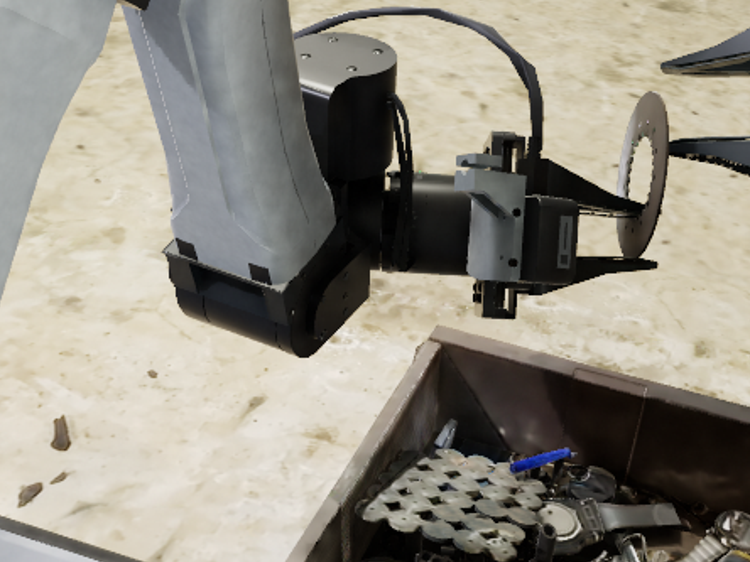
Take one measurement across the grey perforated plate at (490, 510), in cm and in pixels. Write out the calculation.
Actual size ≈ 11.2 cm
Edge pixels: (381, 474), (538, 523)
Size in the image = √((538 − 381)² + (523 − 474)²) = 164 px
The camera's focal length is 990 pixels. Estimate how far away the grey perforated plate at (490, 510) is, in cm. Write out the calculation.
Depth = focal length × actual size / size in the image = 990 × 11.2 / 164 = 67.6 cm
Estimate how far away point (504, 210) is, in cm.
47.1
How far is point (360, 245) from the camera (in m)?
0.50
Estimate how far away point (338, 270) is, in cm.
48.4
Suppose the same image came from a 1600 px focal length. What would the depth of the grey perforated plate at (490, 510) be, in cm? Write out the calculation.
Depth = focal length × actual size / size in the image = 1600 × 11.2 / 164 = 109.3 cm
